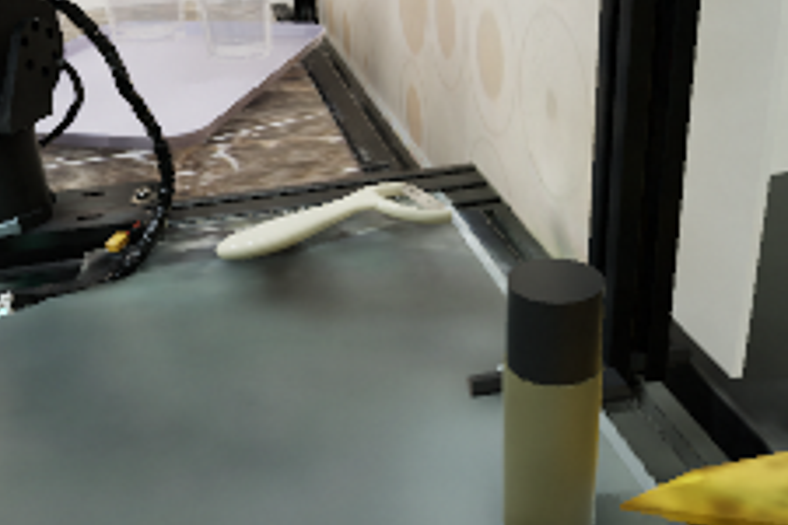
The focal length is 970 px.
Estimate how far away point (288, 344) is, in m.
0.49
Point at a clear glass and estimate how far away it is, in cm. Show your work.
Position in the image: (246, 22)
Endpoints: (196, 10), (269, 10)
Size in the image = 269 − 196 = 73 px
Physical size ≈ 7.3 cm
Distance = focal length × physical size / size in the image = 970 × 7.3 / 73 = 97.0 cm
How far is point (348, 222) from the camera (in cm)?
61.8
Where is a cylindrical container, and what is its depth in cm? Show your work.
Position in the image: (558, 383)
Endpoints: (504, 404), (598, 407)
Size in the image = √((598 − 504)² + (407 − 404)²) = 94 px
Physical size ≈ 3.1 cm
Distance = focal length × physical size / size in the image = 970 × 3.1 / 94 = 32.0 cm
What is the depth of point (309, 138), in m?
0.78
